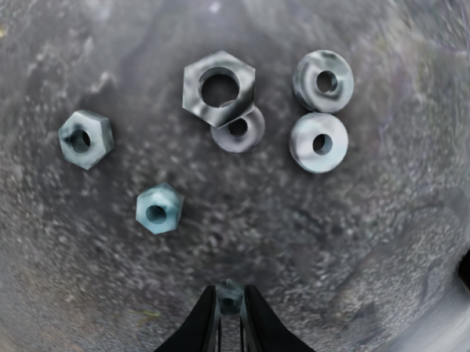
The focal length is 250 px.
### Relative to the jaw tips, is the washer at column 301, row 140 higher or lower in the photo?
Higher.

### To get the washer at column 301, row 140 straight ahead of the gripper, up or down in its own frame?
Up.

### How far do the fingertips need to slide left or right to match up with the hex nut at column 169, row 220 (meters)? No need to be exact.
Left by 0.02 m.

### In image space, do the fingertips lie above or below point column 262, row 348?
Above.

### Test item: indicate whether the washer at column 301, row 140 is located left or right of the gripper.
Right.

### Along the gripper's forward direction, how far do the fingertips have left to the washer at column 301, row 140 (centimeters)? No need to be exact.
1 cm.

